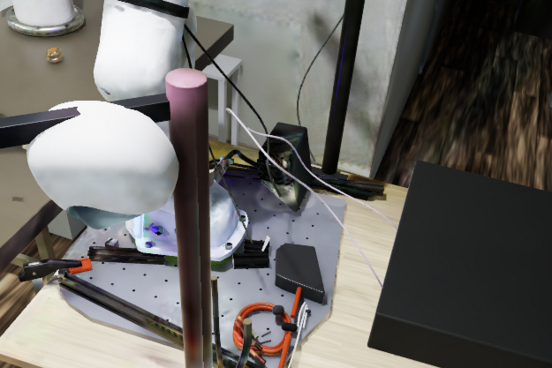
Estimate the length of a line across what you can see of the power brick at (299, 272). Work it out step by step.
True size ≈ 8.2 cm
Opposite edges: (274, 269), (321, 275)
Size in the image = sqrt((321 - 274)^2 + (275 - 269)^2) = 47 px
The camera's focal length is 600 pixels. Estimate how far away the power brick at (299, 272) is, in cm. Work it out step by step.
Depth = focal length * true size / size in the image = 600 * 8.2 / 47 = 104.7 cm
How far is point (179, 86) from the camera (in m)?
0.49
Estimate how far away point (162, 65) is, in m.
0.80
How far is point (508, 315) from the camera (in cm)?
96.4
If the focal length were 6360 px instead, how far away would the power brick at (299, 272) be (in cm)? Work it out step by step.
Depth = focal length * true size / size in the image = 6360 * 8.2 / 47 = 1109.6 cm
